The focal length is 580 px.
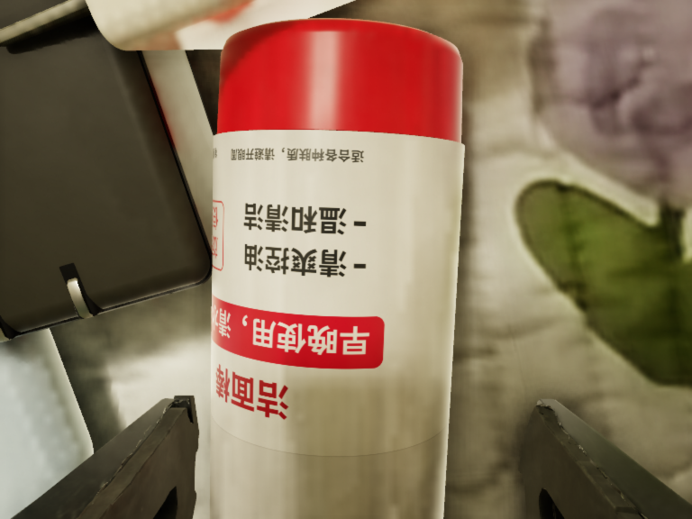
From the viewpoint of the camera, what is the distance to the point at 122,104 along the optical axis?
0.075 m

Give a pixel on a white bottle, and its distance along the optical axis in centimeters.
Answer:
[308, 310], 7.0 centimeters

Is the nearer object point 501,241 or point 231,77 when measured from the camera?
point 231,77

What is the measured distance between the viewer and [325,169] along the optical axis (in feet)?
0.224

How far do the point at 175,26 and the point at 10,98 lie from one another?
27mm

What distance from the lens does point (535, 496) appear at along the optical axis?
9.0cm

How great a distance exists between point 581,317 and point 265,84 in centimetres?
6.6

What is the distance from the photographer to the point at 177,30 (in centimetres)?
6.5

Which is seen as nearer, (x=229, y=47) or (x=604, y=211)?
(x=229, y=47)

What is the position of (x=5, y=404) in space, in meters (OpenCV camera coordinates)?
(-0.056, 0.024, 0.097)

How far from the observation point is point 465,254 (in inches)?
4.01

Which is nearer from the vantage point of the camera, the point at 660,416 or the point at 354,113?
the point at 354,113

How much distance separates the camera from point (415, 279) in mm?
73

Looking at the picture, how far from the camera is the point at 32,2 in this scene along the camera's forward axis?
0.072m

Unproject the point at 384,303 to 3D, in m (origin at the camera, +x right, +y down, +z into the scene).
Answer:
(0.005, 0.005, 0.071)

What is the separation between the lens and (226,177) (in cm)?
7.5

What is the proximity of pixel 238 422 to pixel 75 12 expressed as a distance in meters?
0.054

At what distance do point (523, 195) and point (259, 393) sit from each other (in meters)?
0.055
